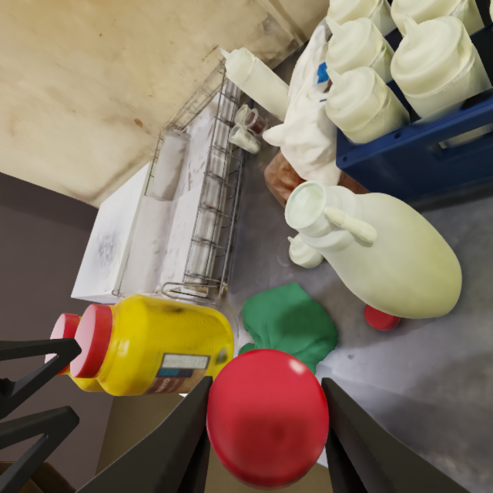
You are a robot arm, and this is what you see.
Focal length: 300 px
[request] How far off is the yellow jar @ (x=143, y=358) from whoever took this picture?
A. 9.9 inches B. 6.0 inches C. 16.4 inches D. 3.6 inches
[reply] C
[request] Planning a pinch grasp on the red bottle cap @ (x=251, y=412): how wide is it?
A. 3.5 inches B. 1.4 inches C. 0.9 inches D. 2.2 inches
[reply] B
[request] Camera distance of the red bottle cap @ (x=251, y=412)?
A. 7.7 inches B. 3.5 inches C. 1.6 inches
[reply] B
